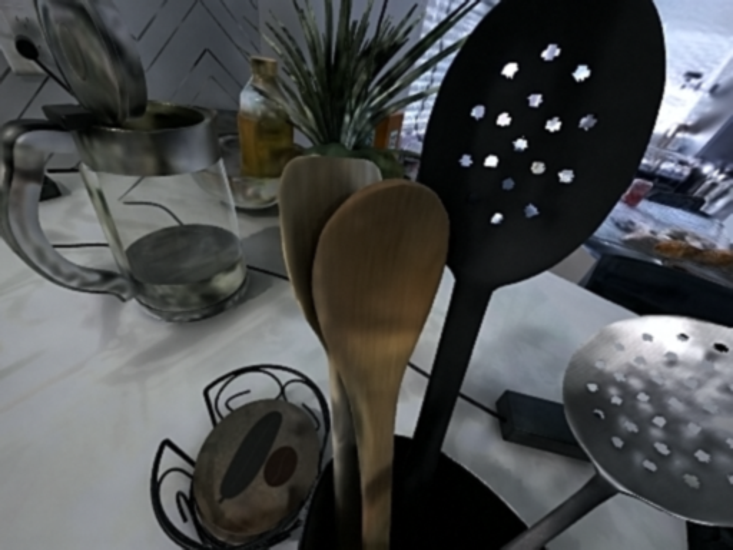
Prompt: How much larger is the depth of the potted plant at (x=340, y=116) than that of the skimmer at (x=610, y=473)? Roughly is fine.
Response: Close to 32 cm.

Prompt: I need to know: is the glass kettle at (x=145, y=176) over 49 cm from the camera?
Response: No.

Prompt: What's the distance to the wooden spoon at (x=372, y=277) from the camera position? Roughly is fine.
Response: Approximately 12 cm.

